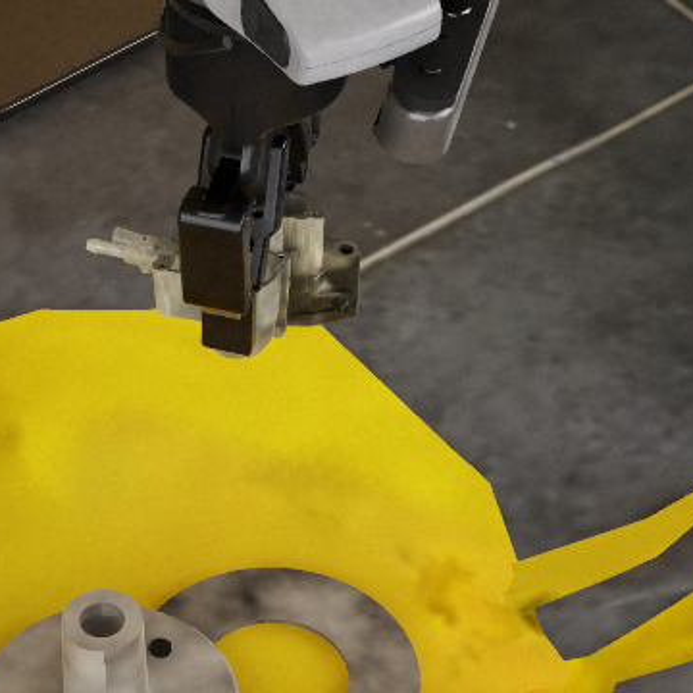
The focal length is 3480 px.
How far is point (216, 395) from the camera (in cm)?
154.3
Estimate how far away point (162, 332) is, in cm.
157.3
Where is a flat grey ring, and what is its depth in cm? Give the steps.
Pixel: (389, 668)
Edges: (196, 583), (417, 662)
Apparent size = √((417 − 196)² + (662 − 583)²) = 235 px
Actual size ≈ 10.0 cm
Depth = focal length × actual size ÷ apparent size = 3480 × 10.0 ÷ 235 = 148.1 cm
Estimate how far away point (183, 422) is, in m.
1.529
